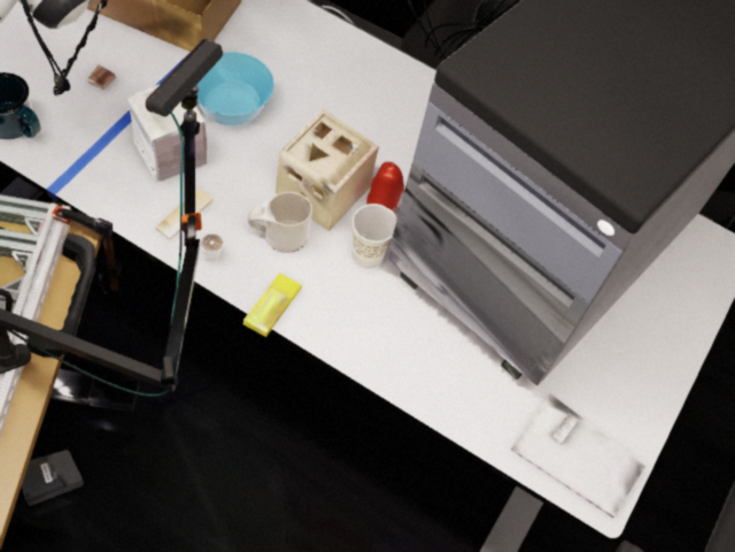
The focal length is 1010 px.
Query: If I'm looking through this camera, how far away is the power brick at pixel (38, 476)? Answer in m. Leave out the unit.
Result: 2.43
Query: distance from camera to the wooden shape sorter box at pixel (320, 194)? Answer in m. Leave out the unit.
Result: 2.07
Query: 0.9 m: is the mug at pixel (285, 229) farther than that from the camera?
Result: yes
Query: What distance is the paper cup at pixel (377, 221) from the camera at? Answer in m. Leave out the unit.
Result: 1.97
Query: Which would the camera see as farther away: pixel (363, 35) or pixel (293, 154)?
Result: pixel (363, 35)
